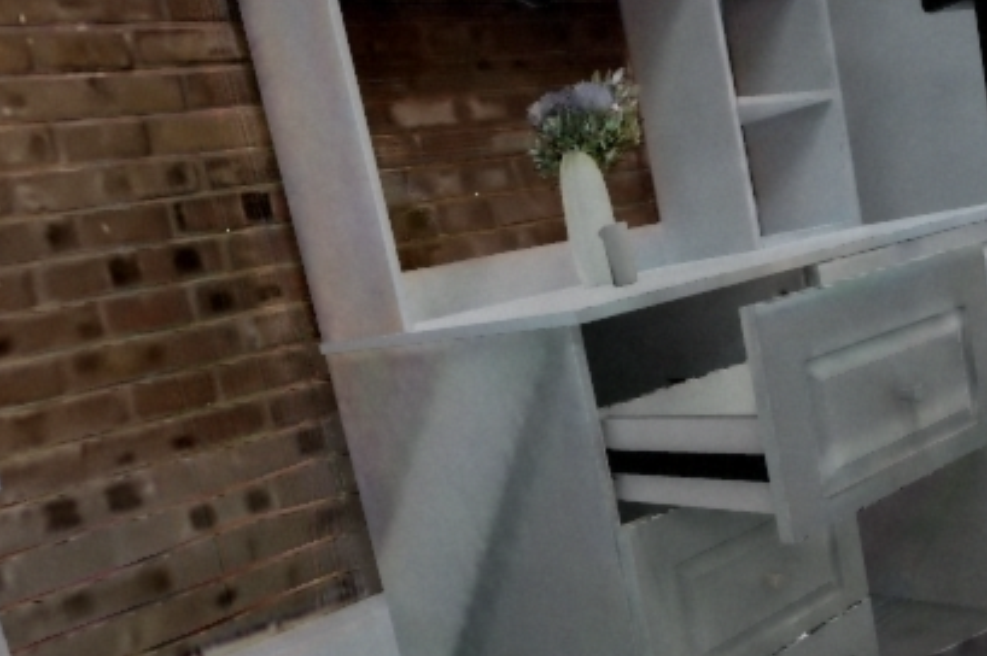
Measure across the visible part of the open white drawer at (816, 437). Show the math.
Real size ≈ 22.3 cm
Edges: (777, 297), (840, 520)
Size in the image = √((840 - 777)² + (520 - 297)²) = 232 px
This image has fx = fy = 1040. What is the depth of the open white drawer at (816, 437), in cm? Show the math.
Depth = focal length · real size / size in the image = 1040 · 22.3 / 232 = 100.0 cm
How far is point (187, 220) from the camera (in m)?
1.477
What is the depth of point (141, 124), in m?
1.437
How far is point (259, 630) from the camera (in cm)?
154.3
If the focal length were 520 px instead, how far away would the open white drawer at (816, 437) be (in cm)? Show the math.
Depth = focal length · real size / size in the image = 520 · 22.3 / 232 = 50.0 cm
